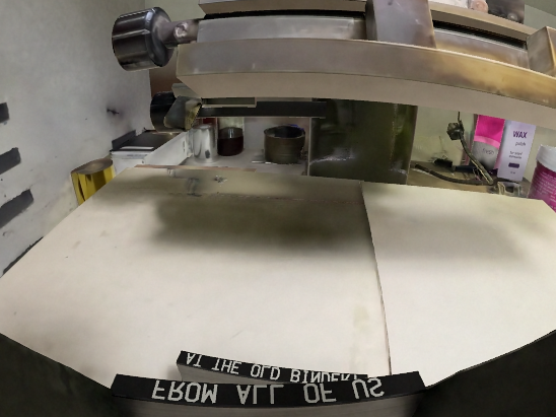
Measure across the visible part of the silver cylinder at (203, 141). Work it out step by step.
Real size ≈ 7.7 cm
Opposite edges: (202, 124), (205, 158)
Apparent size = √((205 − 202)² + (158 − 124)²) = 34 px
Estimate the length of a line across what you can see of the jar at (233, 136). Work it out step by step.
Real size ≈ 5.7 cm
Opposite edges: (217, 136), (243, 136)
Apparent size = 243 − 217 = 26 px
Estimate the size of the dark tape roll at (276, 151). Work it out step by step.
Real size ≈ 8.3 cm
Opposite edges: (263, 145), (304, 145)
Apparent size = 304 − 263 = 41 px
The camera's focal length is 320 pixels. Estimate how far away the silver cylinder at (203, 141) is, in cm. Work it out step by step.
Depth = focal length × real size / apparent size = 320 × 7.7 / 34 = 72.5 cm
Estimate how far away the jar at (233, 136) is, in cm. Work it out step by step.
Depth = focal length × real size / apparent size = 320 × 5.7 / 26 = 70.2 cm
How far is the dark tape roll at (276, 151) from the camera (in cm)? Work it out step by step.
Depth = focal length × real size / apparent size = 320 × 8.3 / 41 = 64.8 cm
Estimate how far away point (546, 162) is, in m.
0.38
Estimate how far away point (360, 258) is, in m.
0.20
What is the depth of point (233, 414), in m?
0.06
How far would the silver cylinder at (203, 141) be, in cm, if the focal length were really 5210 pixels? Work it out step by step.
Depth = focal length × real size / apparent size = 5210 × 7.7 / 34 = 1179.9 cm
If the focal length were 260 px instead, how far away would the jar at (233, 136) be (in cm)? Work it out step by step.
Depth = focal length × real size / apparent size = 260 × 5.7 / 26 = 57.0 cm
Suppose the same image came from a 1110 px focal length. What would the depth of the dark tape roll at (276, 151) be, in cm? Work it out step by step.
Depth = focal length × real size / apparent size = 1110 × 8.3 / 41 = 224.7 cm
